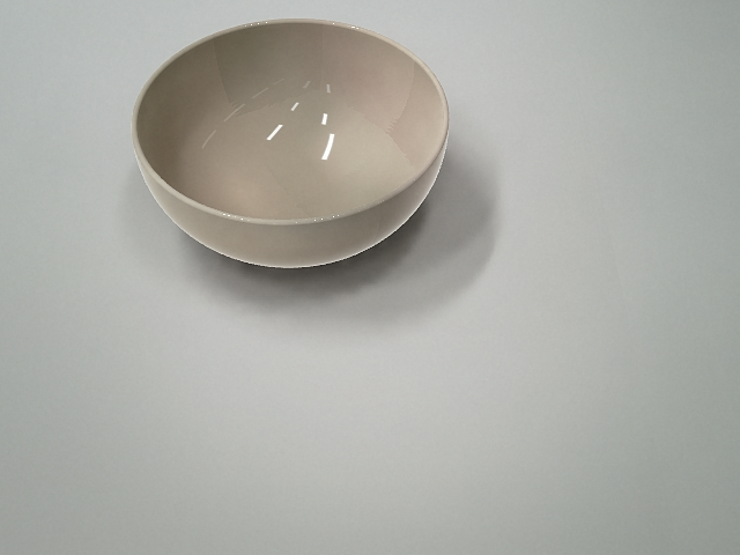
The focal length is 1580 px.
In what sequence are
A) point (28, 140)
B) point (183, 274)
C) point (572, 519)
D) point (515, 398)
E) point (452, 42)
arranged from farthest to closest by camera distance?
1. point (452, 42)
2. point (28, 140)
3. point (183, 274)
4. point (515, 398)
5. point (572, 519)

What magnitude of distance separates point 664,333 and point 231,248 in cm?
20.6

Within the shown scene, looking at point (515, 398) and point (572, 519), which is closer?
point (572, 519)

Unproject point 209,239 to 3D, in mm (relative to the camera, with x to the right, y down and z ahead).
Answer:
(-73, -17, 727)

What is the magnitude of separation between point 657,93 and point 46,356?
1.183 feet

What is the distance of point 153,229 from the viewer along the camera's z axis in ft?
2.610

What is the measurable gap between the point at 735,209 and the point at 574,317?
115 millimetres

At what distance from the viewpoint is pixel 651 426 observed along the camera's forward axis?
0.704 meters

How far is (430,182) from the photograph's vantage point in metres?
0.740

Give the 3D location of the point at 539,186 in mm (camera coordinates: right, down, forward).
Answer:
(87, -47, 814)

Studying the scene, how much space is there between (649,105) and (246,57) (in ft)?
0.723

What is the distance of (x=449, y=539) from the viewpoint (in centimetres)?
66.4

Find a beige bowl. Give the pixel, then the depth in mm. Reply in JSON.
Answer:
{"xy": [324, 139], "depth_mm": 821}

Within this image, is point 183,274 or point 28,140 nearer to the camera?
point 183,274

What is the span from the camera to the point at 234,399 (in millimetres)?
718

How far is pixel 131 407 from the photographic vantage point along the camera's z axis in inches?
28.16

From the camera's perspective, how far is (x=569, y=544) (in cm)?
66.1

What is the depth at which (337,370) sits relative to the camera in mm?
729
